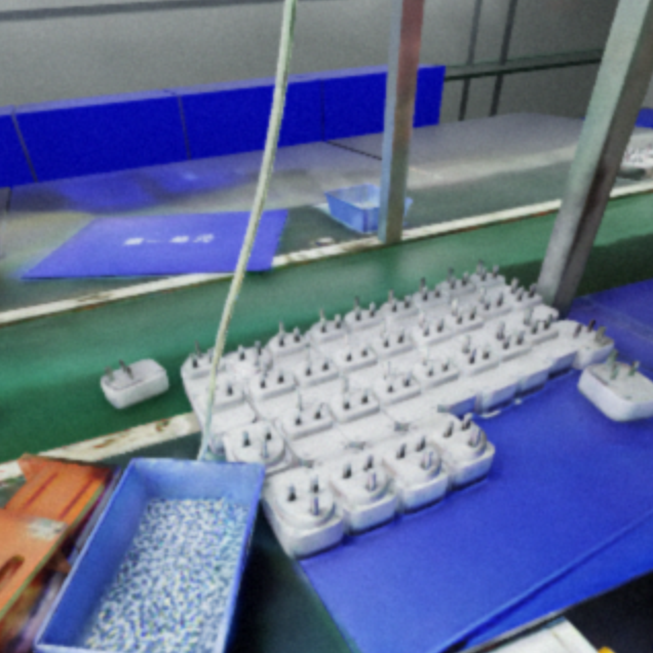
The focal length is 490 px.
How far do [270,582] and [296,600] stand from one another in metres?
0.03

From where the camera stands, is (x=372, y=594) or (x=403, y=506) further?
(x=403, y=506)

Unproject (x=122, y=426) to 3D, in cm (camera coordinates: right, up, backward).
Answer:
(-26.1, -13.0, -57.8)

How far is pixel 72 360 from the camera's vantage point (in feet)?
2.39

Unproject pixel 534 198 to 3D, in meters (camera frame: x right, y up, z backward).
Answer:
(0.501, 0.274, -1.390)

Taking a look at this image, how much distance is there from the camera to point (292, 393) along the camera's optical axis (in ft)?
1.83

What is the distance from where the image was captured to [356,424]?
1.657 feet

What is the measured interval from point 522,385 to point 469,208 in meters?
0.82

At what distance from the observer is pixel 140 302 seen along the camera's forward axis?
0.91 m

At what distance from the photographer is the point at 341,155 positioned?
2.01 metres

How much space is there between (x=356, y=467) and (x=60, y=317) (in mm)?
684

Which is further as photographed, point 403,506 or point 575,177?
point 575,177

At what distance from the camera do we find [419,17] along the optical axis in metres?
0.99

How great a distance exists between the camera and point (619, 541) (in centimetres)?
41.0

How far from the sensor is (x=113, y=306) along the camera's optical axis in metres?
0.90

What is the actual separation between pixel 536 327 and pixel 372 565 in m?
0.39

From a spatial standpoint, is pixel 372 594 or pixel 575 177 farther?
pixel 575 177
